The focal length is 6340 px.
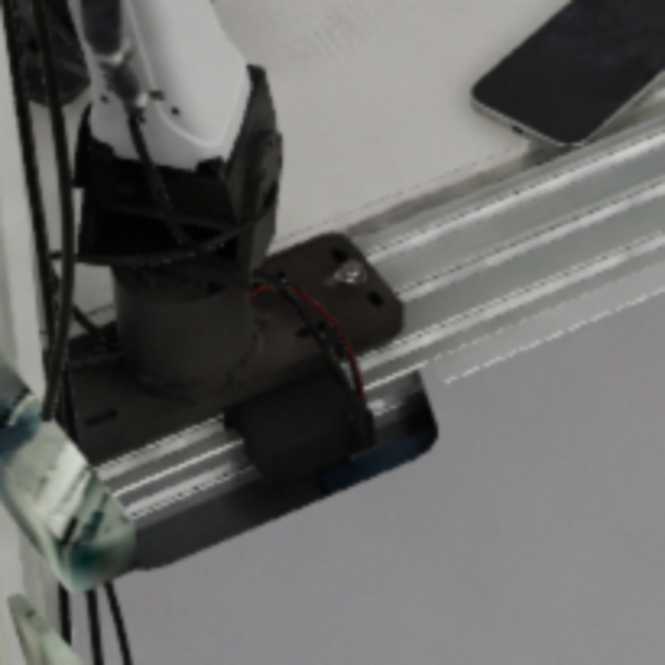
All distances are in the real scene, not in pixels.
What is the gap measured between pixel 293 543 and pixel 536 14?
390 millimetres

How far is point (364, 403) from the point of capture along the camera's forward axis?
9.548ft

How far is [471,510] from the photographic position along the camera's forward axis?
287.4cm

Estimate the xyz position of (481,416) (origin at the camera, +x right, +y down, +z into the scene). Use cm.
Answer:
(6.9, 3.9, 291.8)

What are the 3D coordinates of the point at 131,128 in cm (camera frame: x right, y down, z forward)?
(-8.8, -9.0, 278.3)

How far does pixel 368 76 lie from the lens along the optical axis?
3111 mm

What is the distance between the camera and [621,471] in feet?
9.473

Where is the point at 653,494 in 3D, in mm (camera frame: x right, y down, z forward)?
(146, 74, 2876)

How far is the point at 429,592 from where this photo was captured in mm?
2839

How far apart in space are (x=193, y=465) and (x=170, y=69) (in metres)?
0.233

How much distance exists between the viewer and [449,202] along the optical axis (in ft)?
9.920

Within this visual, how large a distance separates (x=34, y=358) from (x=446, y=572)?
0.433 meters

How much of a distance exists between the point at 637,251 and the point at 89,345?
27.1 cm

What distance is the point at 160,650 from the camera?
2821 mm

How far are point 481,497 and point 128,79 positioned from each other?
0.279 metres

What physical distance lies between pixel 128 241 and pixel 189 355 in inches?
2.35

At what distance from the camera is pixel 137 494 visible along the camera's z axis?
2.902 metres

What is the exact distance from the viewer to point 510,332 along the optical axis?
2.956 m
